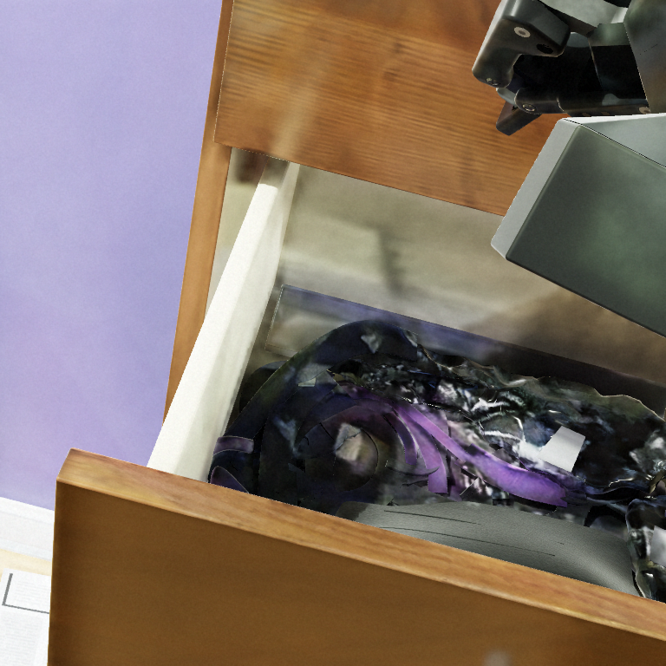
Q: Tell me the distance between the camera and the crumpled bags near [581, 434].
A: roughly 63.0cm
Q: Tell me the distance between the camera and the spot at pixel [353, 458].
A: roughly 62.9cm
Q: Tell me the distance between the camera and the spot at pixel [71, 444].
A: roughly 134.4cm
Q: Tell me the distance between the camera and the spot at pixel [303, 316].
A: roughly 69.3cm
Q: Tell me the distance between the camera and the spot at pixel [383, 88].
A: roughly 51.3cm
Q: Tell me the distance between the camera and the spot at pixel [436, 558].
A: roughly 38.4cm
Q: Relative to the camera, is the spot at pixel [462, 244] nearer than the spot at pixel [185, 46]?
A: yes
